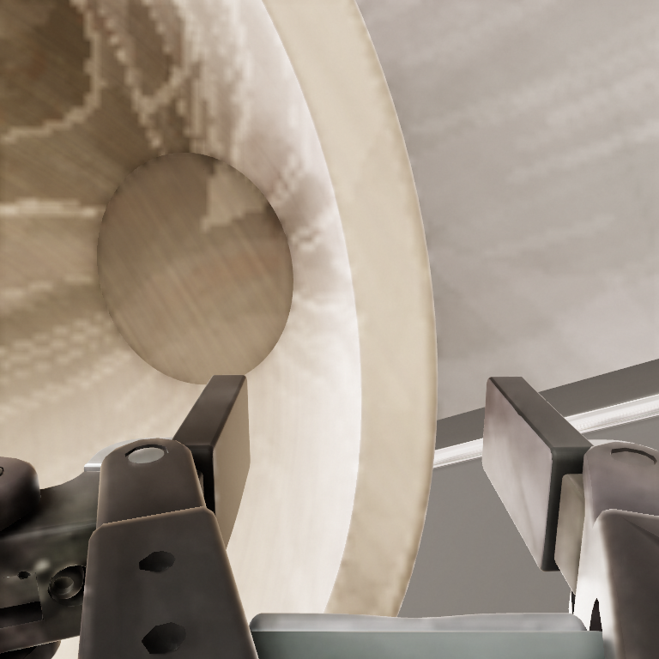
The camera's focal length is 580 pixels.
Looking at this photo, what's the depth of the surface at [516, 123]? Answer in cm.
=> 22.9 cm
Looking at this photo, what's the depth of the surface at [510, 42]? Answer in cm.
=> 22.3 cm
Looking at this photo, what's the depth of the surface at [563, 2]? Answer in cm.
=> 21.3 cm
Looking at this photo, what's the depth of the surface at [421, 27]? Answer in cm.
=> 23.6 cm
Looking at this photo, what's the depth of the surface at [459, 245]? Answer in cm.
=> 25.0 cm
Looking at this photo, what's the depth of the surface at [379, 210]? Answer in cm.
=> 9.6 cm
